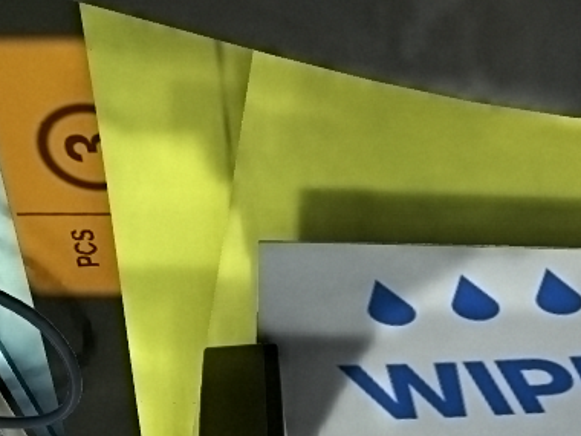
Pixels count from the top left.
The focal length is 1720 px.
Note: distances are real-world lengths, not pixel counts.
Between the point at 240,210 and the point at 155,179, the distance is 0.9 cm.
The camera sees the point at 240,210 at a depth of 17.4 cm.
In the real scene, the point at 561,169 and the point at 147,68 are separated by 4.1 cm, point to point.
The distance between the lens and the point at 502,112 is 16.3 cm.
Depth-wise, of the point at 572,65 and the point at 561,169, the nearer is the point at 572,65.
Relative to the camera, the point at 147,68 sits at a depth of 16.6 cm.
